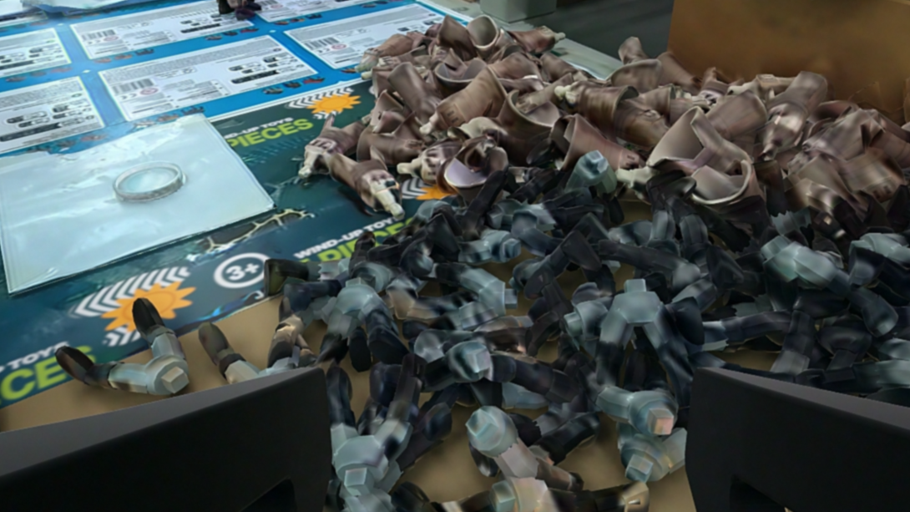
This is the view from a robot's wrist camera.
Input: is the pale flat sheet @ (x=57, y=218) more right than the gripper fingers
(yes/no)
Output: No.
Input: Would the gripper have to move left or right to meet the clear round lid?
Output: It's left for the clear round lid.
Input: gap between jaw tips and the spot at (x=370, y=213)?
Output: 256 mm.
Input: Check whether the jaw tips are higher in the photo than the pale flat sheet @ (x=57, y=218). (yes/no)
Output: No.
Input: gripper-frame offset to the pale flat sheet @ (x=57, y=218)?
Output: You'd move 220 mm to the left, 34 mm down and 239 mm forward.
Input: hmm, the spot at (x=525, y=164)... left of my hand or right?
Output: From what I can see, right.
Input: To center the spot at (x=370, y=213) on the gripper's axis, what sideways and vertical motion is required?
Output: In the end effector's frame, pointing the fingers straight at the spot at (x=370, y=213) calls for a shift of 64 mm to the left and 33 mm down.
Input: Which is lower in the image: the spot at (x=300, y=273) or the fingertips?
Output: In the image, the fingertips appear lower than the spot at (x=300, y=273).
